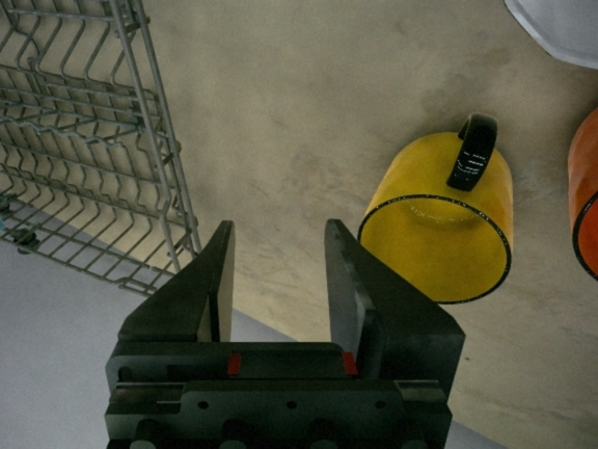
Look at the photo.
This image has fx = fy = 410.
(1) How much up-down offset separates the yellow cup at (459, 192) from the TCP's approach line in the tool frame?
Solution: up: 0.4 inches
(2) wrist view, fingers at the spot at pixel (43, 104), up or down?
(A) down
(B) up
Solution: (B) up
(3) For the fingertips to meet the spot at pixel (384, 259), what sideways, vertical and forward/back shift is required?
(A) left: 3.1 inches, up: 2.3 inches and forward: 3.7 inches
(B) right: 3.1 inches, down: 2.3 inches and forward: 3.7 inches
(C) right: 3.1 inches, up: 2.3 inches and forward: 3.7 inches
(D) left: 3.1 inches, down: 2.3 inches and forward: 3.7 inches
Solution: (B) right: 3.1 inches, down: 2.3 inches and forward: 3.7 inches
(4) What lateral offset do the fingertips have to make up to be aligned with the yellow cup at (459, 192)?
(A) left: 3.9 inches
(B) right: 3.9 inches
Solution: (B) right: 3.9 inches
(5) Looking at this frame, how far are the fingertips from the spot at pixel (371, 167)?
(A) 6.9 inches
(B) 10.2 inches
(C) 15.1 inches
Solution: (A) 6.9 inches
